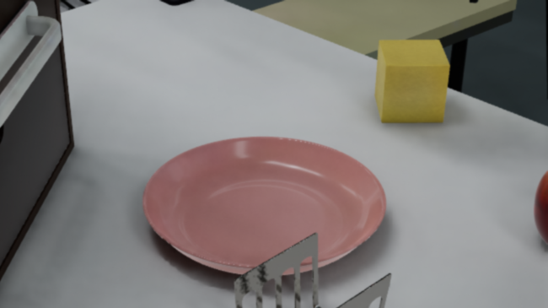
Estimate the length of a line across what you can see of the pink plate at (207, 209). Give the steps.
Actual size ≈ 19.7 cm
Edge pixels: (144, 214), (384, 193)
Size in the image = √((384 - 144)² + (214 - 193)²) = 241 px
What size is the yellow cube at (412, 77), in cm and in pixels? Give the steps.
Actual size ≈ 8.3 cm
Edge pixels: (412, 39), (412, 122)
Size in the image = 122 - 39 = 83 px
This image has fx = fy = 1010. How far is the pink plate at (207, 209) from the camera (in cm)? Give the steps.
Distance = focal length · actual size / size in the image = 1010 · 19.7 / 241 = 82.6 cm
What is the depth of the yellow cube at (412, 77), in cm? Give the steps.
Distance = focal length · actual size / size in the image = 1010 · 8.3 / 83 = 101.0 cm
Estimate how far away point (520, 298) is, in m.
0.745
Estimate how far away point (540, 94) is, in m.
2.701
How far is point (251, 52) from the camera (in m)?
1.118
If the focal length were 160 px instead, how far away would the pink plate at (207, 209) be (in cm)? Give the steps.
Distance = focal length · actual size / size in the image = 160 · 19.7 / 241 = 13.1 cm
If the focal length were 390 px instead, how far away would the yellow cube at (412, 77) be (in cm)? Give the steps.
Distance = focal length · actual size / size in the image = 390 · 8.3 / 83 = 39.0 cm
